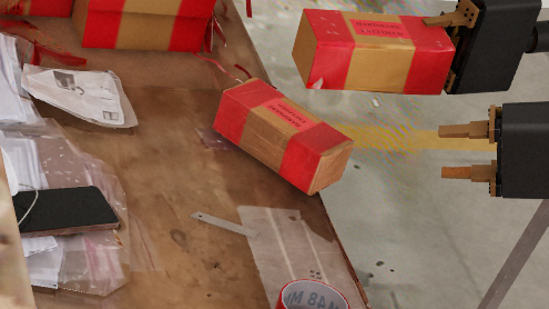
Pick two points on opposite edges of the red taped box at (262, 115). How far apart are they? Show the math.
True size ≈ 9.8 cm
Edges: (241, 148), (278, 92)
Size in the image = √((278 − 241)² + (148 − 92)²) = 67 px
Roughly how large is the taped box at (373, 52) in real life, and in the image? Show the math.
True size ≈ 20.3 cm
Edges: (293, 47), (453, 57)
Size in the image = √((453 − 293)² + (57 − 47)²) = 160 px
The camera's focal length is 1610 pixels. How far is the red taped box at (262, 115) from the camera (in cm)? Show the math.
Depth = focal length × true size / size in the image = 1610 × 9.8 / 67 = 235.5 cm
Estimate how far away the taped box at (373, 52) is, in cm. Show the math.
Depth = focal length × true size / size in the image = 1610 × 20.3 / 160 = 204.3 cm
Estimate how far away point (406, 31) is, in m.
2.040
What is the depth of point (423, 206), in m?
3.663
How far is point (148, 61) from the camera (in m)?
2.424
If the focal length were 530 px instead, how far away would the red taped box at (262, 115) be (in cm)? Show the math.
Depth = focal length × true size / size in the image = 530 × 9.8 / 67 = 77.5 cm
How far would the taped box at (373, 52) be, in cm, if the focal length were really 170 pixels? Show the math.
Depth = focal length × true size / size in the image = 170 × 20.3 / 160 = 21.6 cm
